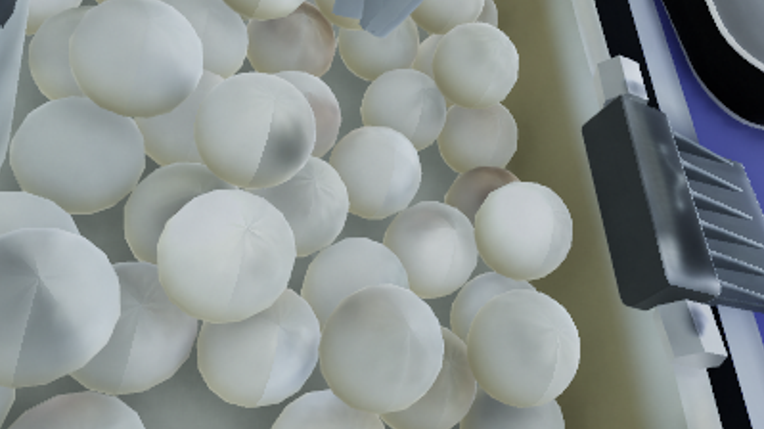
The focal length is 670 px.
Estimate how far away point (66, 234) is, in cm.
17.1
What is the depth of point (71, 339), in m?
0.16
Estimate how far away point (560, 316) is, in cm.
22.6
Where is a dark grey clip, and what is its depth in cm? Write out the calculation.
Location: (701, 207)
Edges: (608, 59), (713, 306)
Span in the image = √((713 - 608)² + (306 - 59)²) = 268 px
Actual span ≈ 10.8 cm
Distance = focal length · actual span / span in the image = 670 · 10.8 / 268 = 27.0 cm
